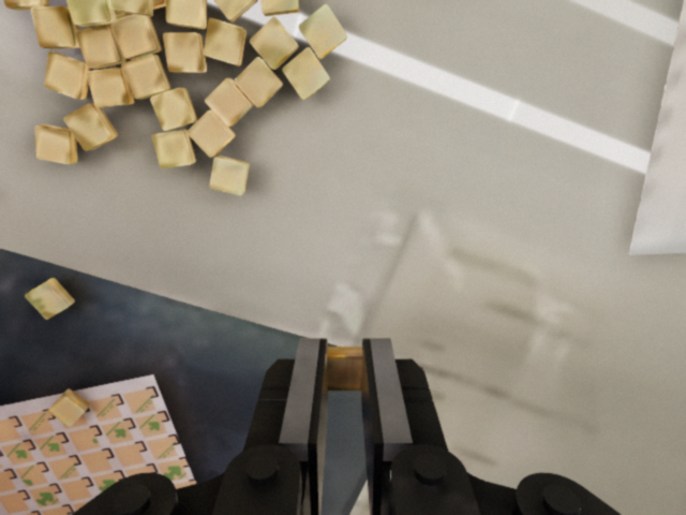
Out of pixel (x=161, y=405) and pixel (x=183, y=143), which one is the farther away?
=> Pixel (x=161, y=405)
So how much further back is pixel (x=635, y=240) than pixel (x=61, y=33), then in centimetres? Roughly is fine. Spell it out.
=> Three centimetres
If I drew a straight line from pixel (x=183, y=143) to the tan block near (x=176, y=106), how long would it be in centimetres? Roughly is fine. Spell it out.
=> One centimetre
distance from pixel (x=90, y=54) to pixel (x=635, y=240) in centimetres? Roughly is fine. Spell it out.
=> Nineteen centimetres
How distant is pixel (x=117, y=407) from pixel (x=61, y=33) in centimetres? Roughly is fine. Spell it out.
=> Thirteen centimetres
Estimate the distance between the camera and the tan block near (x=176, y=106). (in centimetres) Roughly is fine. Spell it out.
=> Fourteen centimetres
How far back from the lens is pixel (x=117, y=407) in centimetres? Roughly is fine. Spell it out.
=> Eighteen centimetres
